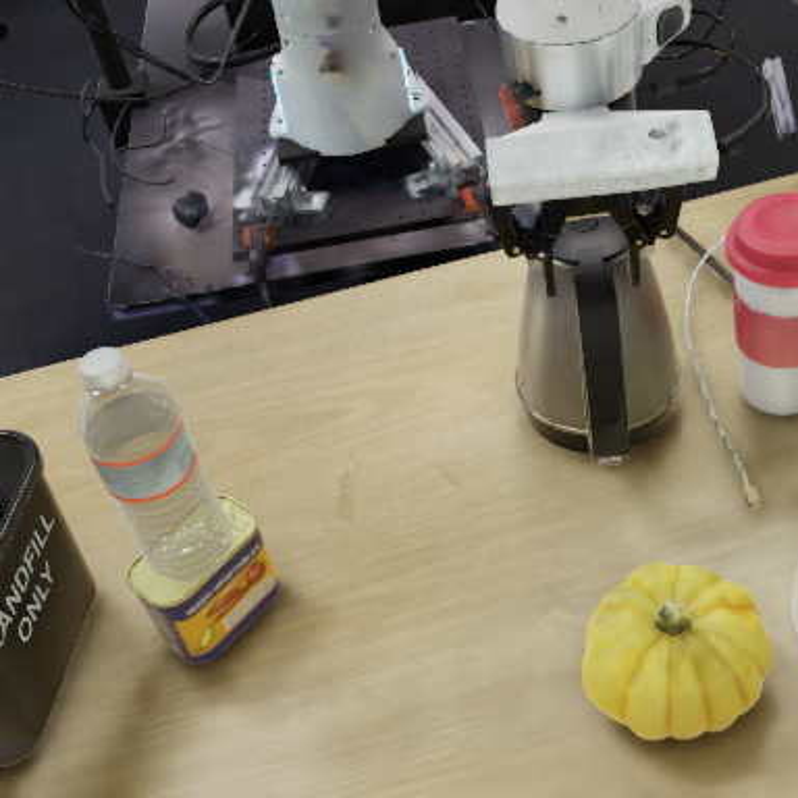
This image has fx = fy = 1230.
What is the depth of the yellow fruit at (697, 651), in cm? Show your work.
Physical size ≈ 12.6 cm
Endpoints: (586, 651), (772, 651)
Size in the image = 772 - 586 = 186 px
Distance from the camera = focal length * physical size / size in the image = 1230 * 12.6 / 186 = 83.3 cm
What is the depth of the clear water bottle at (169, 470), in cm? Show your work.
Physical size ≈ 6.2 cm
Endpoints: (111, 496), (201, 457)
Size in the image = sqrt((201 - 111)^2 + (496 - 457)^2) = 98 px
Distance from the camera = focal length * physical size / size in the image = 1230 * 6.2 / 98 = 77.8 cm
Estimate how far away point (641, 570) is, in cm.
86.5
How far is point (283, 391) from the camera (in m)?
1.12
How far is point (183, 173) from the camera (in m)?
1.51
